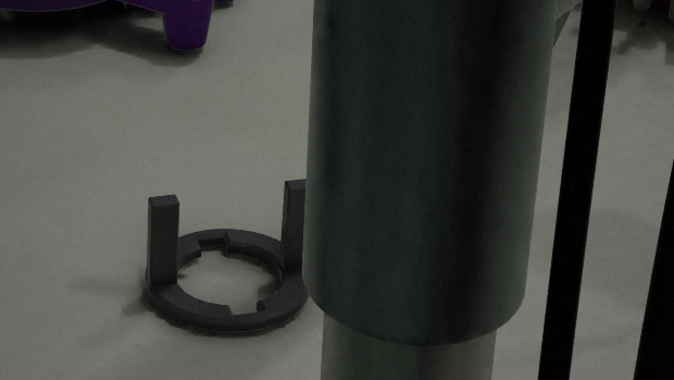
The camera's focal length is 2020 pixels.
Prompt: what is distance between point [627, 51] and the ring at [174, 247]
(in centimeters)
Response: 24.3

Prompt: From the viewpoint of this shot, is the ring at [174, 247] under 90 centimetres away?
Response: Yes.

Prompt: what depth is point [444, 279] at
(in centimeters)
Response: 27.3

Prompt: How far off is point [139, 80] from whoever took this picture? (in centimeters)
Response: 72.9

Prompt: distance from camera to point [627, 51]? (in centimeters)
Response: 77.4

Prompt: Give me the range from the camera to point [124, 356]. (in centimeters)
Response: 59.0

